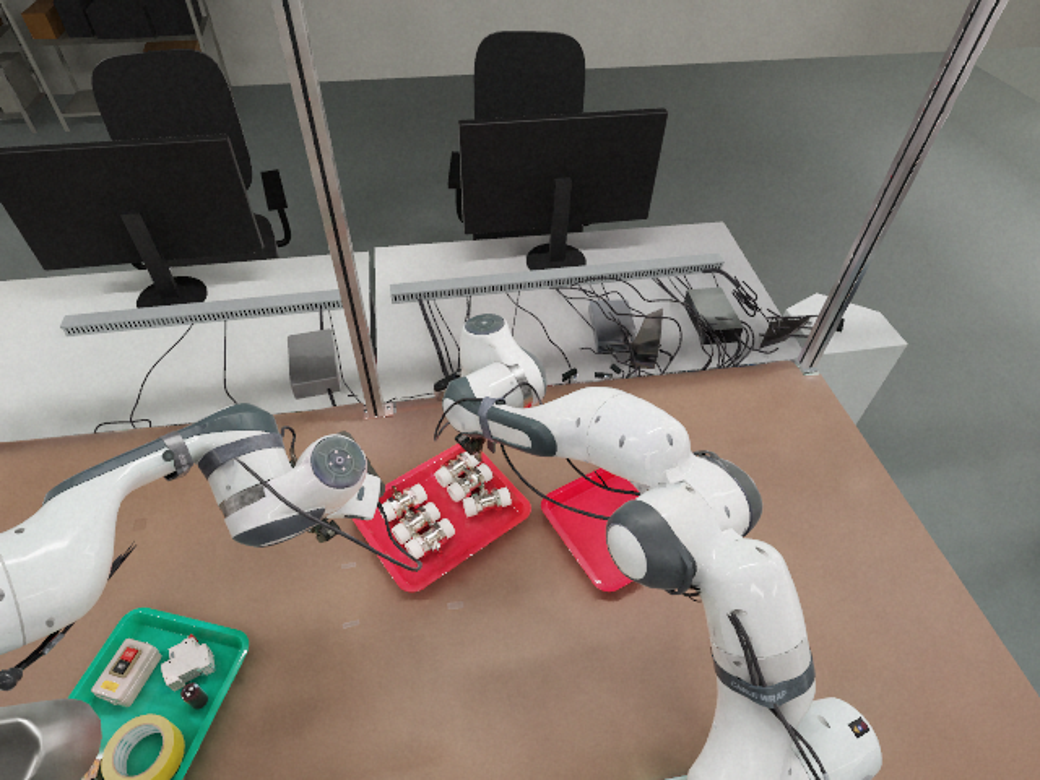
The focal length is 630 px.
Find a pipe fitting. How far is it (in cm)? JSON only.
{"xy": [410, 530], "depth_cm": 135.1}
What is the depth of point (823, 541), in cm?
140.6
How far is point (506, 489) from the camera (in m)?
1.423
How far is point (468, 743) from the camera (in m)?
1.117
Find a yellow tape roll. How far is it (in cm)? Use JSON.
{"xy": [134, 730], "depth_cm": 107.7}
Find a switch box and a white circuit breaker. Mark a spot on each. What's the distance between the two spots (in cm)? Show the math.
Switch box: pixel (114, 689), depth ≈ 111.4 cm
White circuit breaker: pixel (182, 663), depth ≈ 116.1 cm
Offset in the image plane ≈ 9.9 cm
Depth offset = 116.1 - 111.4 = 4.7 cm
Distance = √(offset in the image plane² + depth offset²) = √(9.9² + 4.7²) = 11.0 cm
